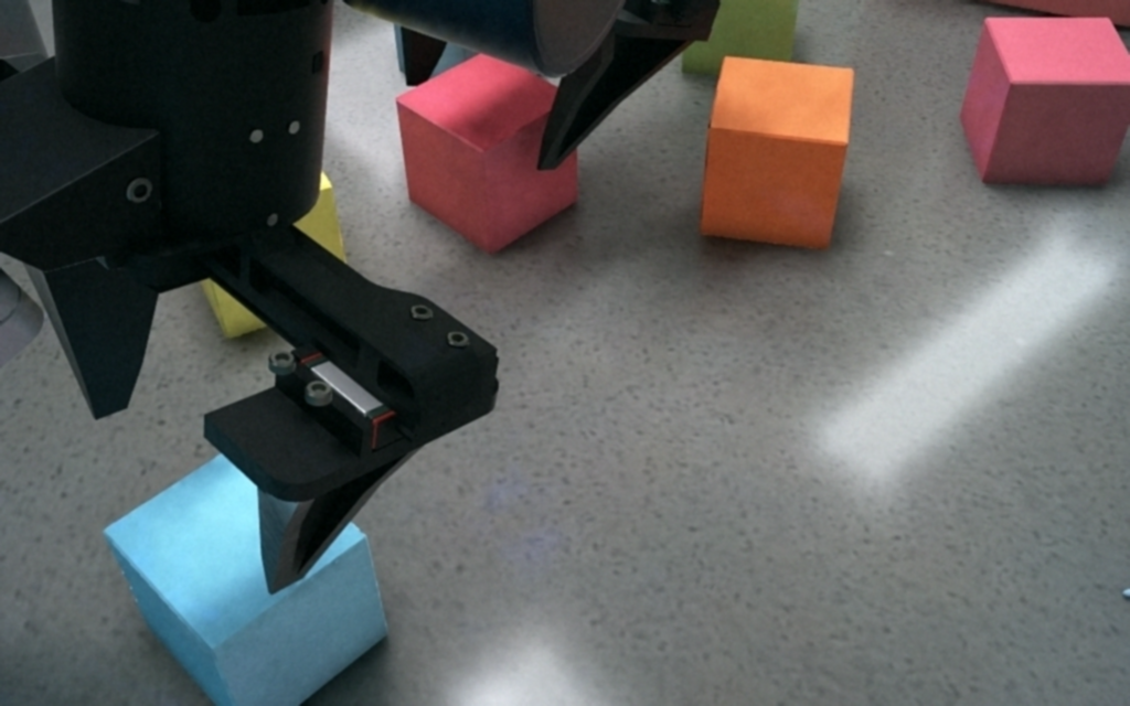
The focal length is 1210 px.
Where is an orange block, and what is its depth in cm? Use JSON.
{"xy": [769, 198], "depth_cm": 51.5}
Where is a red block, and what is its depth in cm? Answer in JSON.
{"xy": [1043, 129], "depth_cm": 53.7}
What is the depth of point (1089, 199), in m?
0.552
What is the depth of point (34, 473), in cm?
44.6
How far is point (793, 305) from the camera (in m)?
0.505
